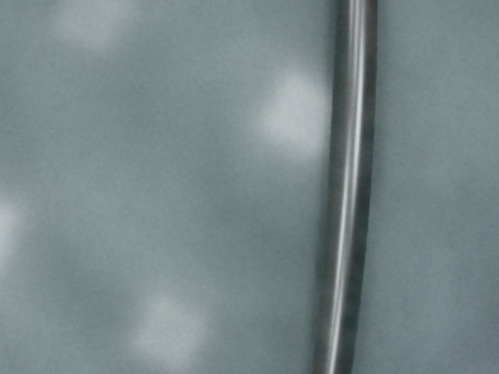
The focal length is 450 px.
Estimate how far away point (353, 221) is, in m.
0.299
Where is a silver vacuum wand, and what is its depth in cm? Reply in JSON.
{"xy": [352, 251], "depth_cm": 30.0}
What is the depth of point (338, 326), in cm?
30.4
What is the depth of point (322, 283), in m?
0.314
